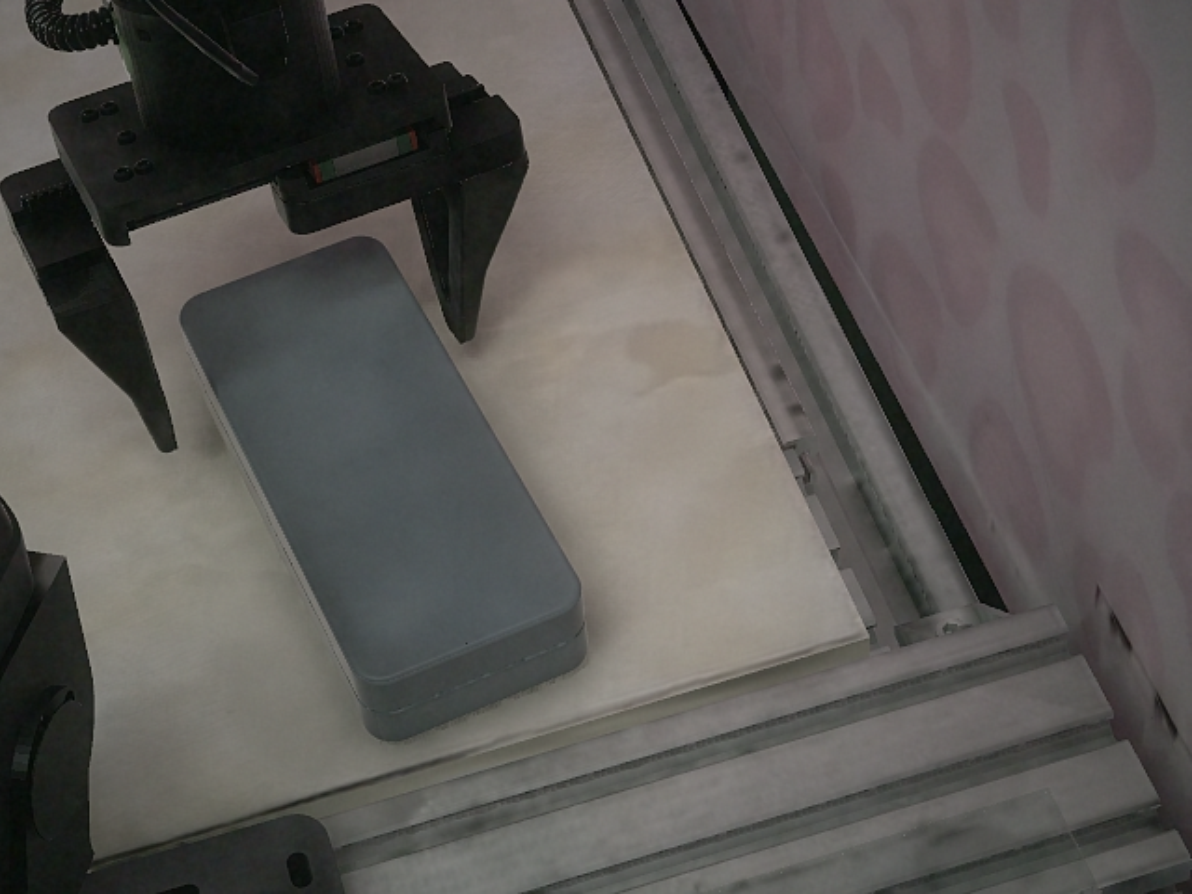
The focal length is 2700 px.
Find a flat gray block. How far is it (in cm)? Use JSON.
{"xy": [315, 393], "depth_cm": 79.9}
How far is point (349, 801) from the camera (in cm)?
75.0
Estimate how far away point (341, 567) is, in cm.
75.6
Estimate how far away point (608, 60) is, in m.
0.946
